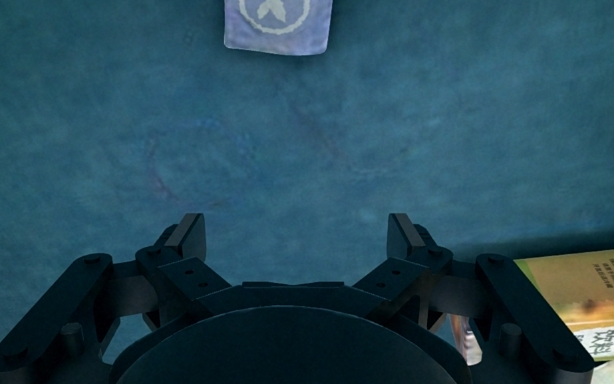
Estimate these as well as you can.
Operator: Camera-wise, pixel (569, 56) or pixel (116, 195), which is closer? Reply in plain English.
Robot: I'd say pixel (569, 56).
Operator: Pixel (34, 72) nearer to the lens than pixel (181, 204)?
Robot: Yes
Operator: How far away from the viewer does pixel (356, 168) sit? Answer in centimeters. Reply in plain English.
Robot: About 30.2 cm from the camera.
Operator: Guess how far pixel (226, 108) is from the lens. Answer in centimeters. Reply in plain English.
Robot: I'd estimate 28.0 cm.
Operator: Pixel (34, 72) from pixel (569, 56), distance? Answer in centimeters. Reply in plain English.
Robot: 30.5 cm
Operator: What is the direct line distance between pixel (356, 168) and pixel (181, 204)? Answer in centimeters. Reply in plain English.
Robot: I get 12.5 cm.
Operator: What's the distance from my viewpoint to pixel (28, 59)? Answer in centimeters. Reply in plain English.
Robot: 26.5 cm.
